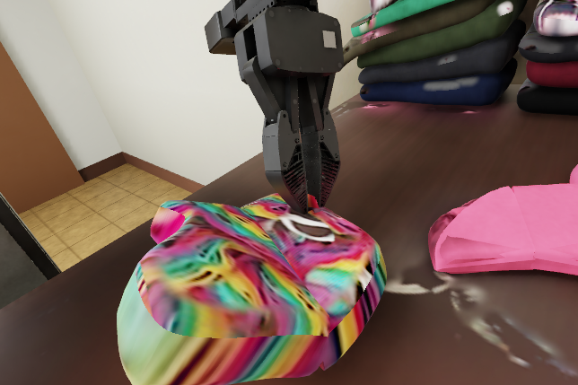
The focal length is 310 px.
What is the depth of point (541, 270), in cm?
27.3
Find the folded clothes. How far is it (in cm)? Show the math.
Position in the image: (434, 74)
Endpoints: (439, 30), (476, 105)
Apparent span = √((476 - 439)² + (105 - 30)²) = 84 px
Physical span ≈ 15.7 cm
Depth = focal length × physical span / apparent span = 310 × 15.7 / 84 = 57.9 cm
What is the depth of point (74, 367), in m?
0.271
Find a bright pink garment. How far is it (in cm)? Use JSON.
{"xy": [515, 229], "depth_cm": 27.8}
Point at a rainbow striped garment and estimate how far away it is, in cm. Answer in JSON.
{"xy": [206, 290], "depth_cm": 13.4}
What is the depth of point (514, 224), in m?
0.281
